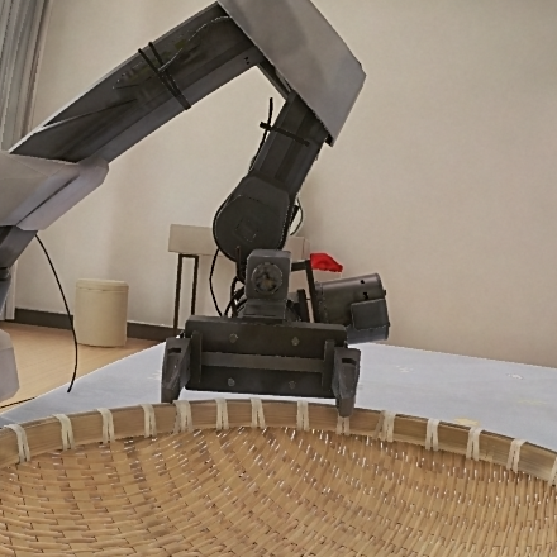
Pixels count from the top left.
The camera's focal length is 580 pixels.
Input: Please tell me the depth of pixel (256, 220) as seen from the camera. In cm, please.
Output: Roughly 44.3 cm
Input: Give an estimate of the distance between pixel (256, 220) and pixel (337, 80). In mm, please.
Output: Roughly 128 mm
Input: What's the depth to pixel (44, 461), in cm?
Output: Roughly 24.5 cm
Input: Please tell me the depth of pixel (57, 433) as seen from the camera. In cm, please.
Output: Roughly 25.4 cm
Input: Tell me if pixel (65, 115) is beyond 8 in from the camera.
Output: Yes
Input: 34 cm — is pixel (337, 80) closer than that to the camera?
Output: No
